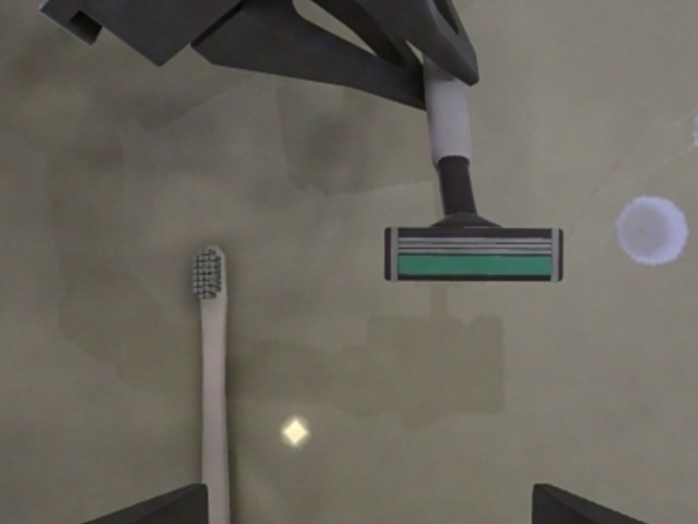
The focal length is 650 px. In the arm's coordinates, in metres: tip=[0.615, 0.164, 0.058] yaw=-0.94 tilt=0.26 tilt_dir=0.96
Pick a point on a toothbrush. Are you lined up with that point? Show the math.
Toothbrush: pixel (206, 264)
Going straight down, the gripper lands at: (411, 384)
Gap right in the image ≈ -0.080 m
Gap up in the image ≈ 0.048 m
Image right, in the arm's axes = (cos(yaw), sin(yaw)) = (cos(-0.94), sin(-0.94)) = (0.590, -0.808)
Image up, in the arm's axes = (-sin(yaw), cos(yaw)) = (0.808, 0.590)
Move = gap right · image right + gap up · image up = -0.080 · (0.590, -0.808) + 0.048 · (0.808, 0.590) = (-0.008, 0.093) m
New position = tip + move = (0.615, 0.164) + (-0.008, 0.093) = (0.607, 0.257) m
Distance to move = √((-0.008)² + 0.093²) = 0.093 m
Lined up (within 0.02 m)? 0.093 ≥ 0.02, so no
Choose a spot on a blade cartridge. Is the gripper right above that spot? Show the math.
Blade cartridge: pixel (403, 262)
Going straight down, the gripper lands at: (411, 384)
Gap right in the image ≈ 0.005 m
Gap up in the image ≈ 0.044 m
Image right, in the arm's axes = (cos(yaw), sin(yaw)) = (cos(-0.94), sin(-0.94)) = (0.590, -0.808)
Image up, in the arm's axes = (-sin(yaw), cos(yaw)) = (0.808, 0.590)
Move = gap right · image right + gap up · image up = 0.005 · (0.590, -0.808) + 0.044 · (0.808, 0.590) = (0.039, 0.022) m
New position = tip + move = (0.615, 0.164) + (0.039, 0.022) = (0.654, 0.186) m
Distance to move = √(0.039² + 0.022²) = 0.045 m
Lined up (within 0.02 m)? 0.045 ≥ 0.02, so no
